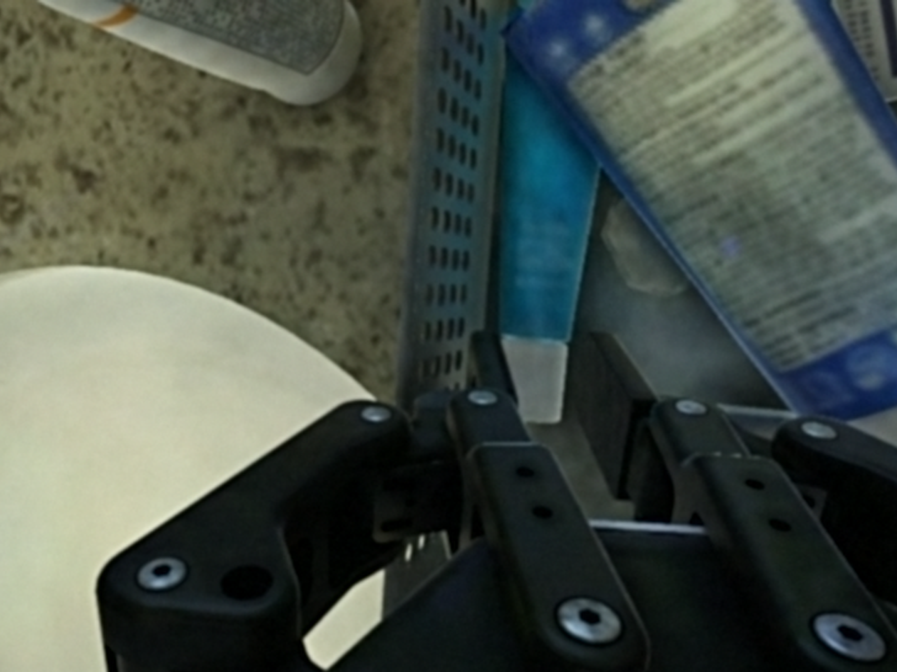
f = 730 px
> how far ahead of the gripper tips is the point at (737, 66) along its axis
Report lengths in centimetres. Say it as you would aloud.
One centimetre
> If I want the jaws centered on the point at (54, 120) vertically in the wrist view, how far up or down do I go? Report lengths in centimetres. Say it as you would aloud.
Five centimetres up
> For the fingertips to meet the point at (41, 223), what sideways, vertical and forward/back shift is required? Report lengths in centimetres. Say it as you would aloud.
Fifteen centimetres left, then two centimetres up, then seven centimetres forward
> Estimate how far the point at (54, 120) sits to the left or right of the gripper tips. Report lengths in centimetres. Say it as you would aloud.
Fifteen centimetres left
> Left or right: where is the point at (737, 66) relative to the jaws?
Right
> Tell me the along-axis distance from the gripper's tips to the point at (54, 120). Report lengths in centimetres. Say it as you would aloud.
Eight centimetres
